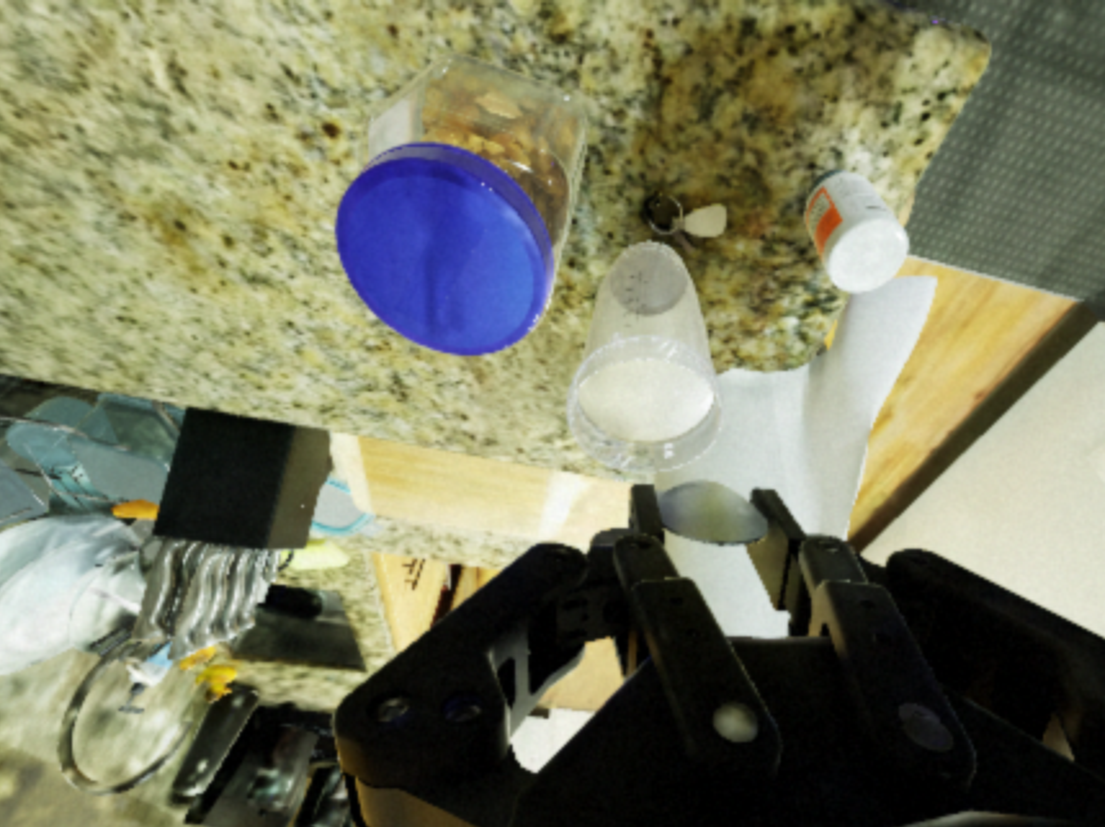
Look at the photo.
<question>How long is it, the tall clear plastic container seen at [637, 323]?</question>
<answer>~16.4 cm</answer>
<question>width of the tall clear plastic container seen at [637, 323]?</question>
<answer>~9.5 cm</answer>
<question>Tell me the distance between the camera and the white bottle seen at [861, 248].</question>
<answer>~34.0 cm</answer>
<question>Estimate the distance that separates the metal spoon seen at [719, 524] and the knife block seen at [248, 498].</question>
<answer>~70.5 cm</answer>
